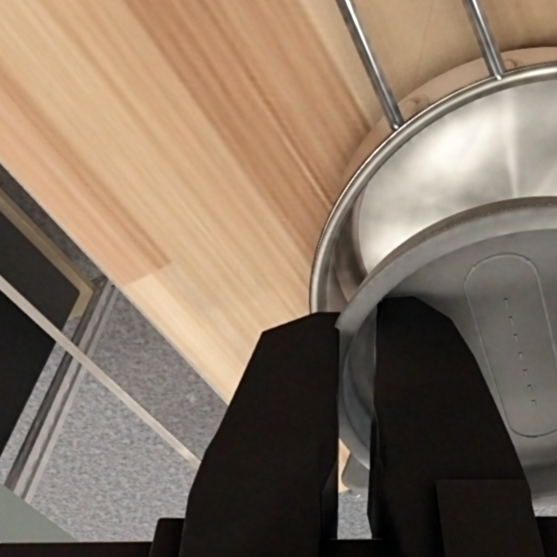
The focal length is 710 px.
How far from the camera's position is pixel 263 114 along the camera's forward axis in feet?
0.521

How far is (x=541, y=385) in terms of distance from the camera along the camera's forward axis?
0.121 m

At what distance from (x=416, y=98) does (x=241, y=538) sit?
0.302ft

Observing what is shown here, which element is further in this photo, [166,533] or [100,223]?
[100,223]

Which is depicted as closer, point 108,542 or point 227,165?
point 108,542

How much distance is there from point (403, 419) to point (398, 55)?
89 mm

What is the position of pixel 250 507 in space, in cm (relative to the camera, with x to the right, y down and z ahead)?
(-0.3, 2.6, 8.0)

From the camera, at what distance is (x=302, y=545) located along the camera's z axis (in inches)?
2.97

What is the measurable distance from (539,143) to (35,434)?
2.026 feet

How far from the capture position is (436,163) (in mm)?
160

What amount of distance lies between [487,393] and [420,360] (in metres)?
0.010

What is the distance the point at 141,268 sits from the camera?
0.187 meters

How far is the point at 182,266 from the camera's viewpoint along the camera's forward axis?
0.186 metres

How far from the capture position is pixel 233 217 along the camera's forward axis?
17.6 cm

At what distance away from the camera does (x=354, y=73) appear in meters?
0.151

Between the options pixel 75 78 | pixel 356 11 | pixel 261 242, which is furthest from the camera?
pixel 261 242

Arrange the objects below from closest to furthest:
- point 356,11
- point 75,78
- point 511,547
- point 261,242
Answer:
point 511,547
point 356,11
point 75,78
point 261,242

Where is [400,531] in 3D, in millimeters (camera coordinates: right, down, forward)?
(13, 28, 76)

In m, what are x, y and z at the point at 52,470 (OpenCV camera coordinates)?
(-0.380, 0.325, 1.221)

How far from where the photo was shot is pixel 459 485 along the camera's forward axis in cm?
7.9

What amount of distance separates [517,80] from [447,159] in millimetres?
39

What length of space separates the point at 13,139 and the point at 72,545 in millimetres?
110
